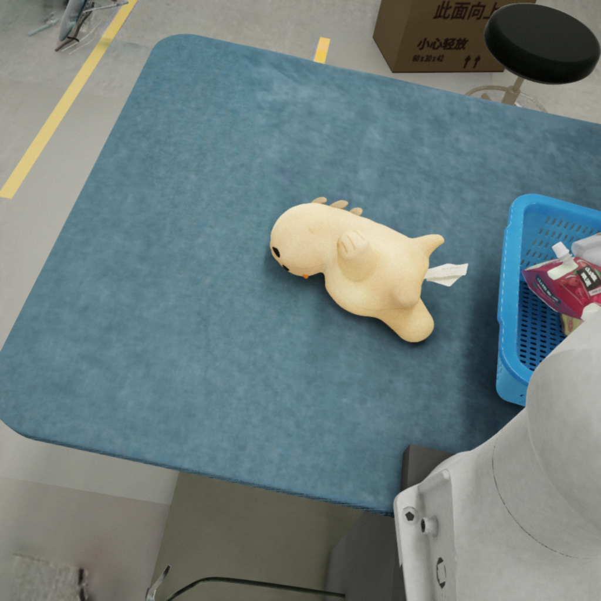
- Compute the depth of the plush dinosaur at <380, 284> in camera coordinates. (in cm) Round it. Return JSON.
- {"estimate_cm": 62}
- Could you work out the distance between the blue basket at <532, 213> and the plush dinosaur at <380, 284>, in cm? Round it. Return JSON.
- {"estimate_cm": 22}
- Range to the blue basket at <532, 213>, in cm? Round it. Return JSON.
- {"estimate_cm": 68}
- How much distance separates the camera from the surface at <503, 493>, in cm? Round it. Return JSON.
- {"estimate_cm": 41}
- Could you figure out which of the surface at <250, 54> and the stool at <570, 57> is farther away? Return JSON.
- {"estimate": "stool at <570, 57>"}
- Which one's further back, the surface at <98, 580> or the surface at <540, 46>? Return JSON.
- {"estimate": "surface at <540, 46>"}
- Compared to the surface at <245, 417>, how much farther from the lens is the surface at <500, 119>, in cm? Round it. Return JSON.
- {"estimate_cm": 35}
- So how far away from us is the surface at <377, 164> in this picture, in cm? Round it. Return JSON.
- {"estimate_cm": 84}
